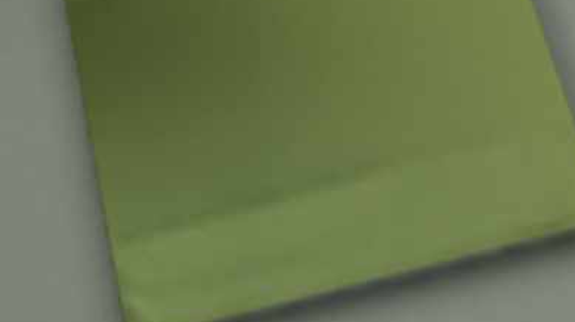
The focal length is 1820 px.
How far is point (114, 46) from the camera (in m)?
0.465
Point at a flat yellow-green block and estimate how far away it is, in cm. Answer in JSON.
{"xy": [204, 105], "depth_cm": 45.9}
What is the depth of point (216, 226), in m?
0.446
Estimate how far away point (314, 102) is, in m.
0.459
